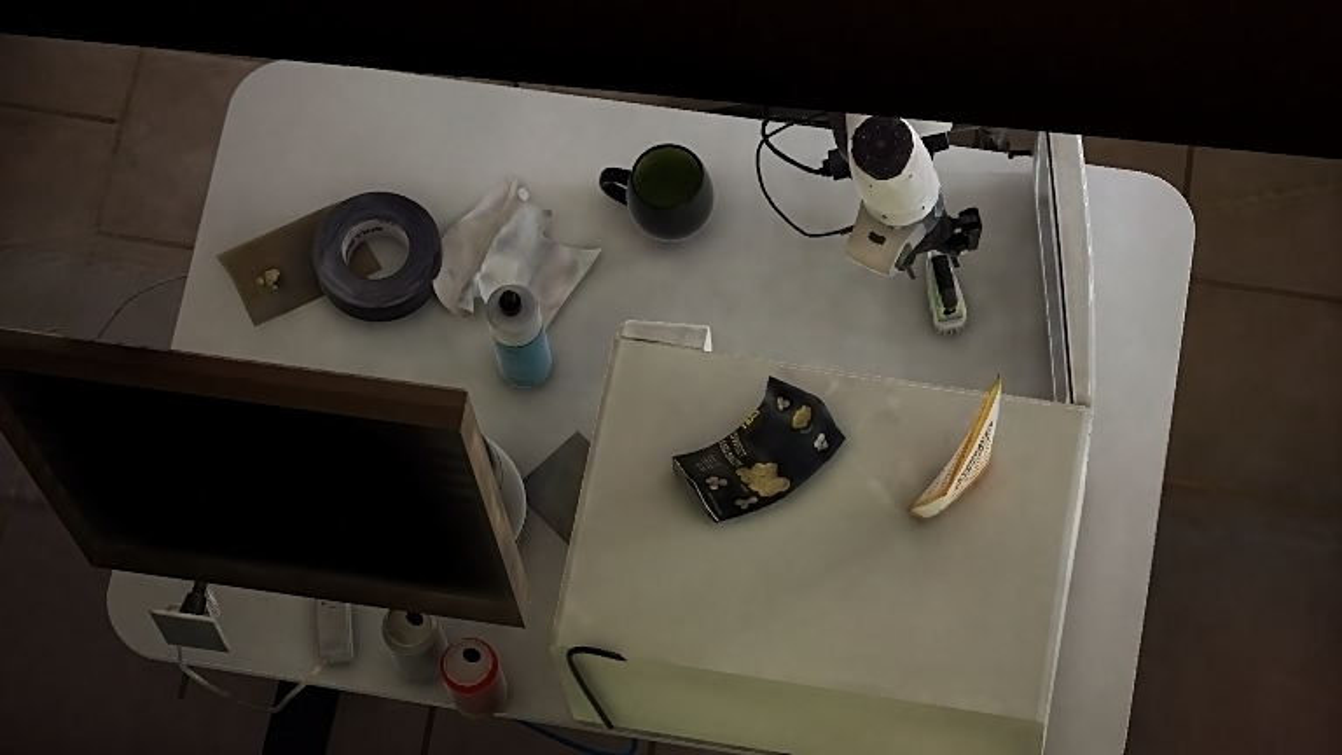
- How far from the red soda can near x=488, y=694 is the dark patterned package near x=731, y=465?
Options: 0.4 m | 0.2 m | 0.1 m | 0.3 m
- 0.4 m
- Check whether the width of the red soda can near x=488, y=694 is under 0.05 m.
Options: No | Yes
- No
